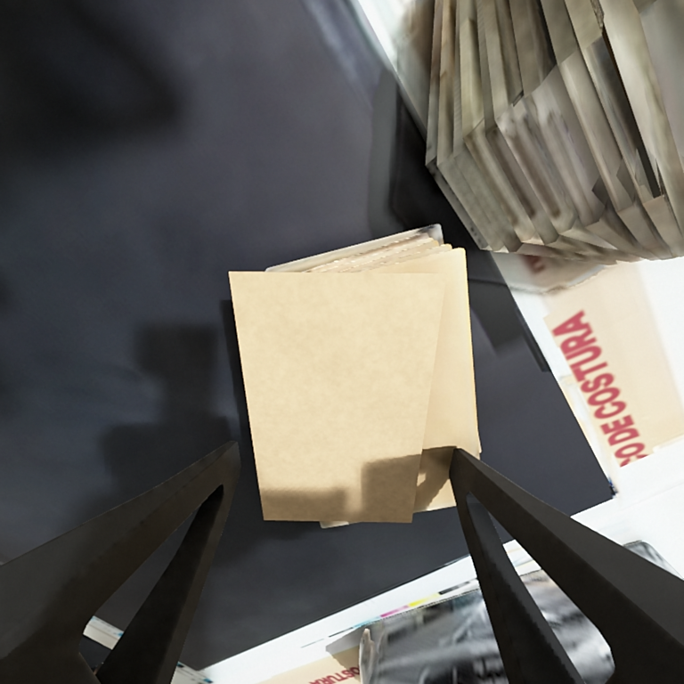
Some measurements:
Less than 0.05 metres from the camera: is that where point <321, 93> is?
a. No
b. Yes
a
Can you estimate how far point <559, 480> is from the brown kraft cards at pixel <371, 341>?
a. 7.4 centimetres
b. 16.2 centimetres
b
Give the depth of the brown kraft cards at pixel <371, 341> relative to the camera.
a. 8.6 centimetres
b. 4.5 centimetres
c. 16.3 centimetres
a
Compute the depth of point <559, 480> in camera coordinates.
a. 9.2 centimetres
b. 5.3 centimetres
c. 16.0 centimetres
c
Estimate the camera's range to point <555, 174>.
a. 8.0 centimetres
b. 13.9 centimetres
a
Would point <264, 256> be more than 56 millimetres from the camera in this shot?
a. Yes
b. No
a
